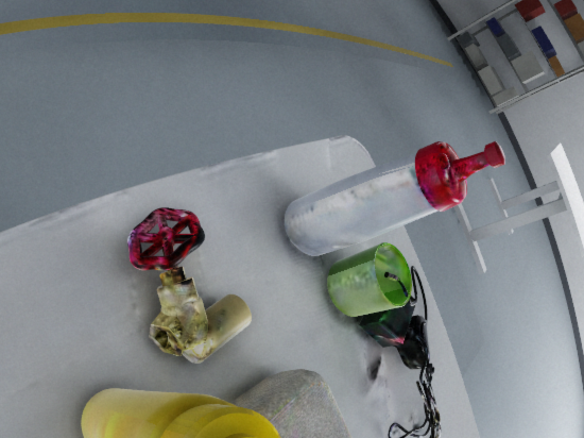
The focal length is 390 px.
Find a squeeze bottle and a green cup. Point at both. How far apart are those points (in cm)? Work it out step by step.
Squeeze bottle: at (335, 218), depth ≈ 29.8 cm
Green cup: at (368, 285), depth ≈ 32.0 cm
Offset in the image plane ≈ 6.2 cm
Depth offset = 32.0 − 29.8 = 2.2 cm
Distance = √(offset in the image plane² + depth offset²) = √(6.2² + 2.2²) = 6.6 cm
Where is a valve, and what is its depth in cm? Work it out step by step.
Pixel: (196, 334)
Edges: (141, 221), (215, 351)
Size in the image = √((215 − 141)² + (351 − 221)²) = 150 px
Actual size ≈ 9.8 cm
Distance from the camera = focal length × actual size / size in the image = 390 × 9.8 / 150 = 25.5 cm
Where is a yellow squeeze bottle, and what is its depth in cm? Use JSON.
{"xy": [105, 425], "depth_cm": 15.3}
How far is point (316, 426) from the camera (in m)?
0.25
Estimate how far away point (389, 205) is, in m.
0.26
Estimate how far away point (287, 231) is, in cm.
34.1
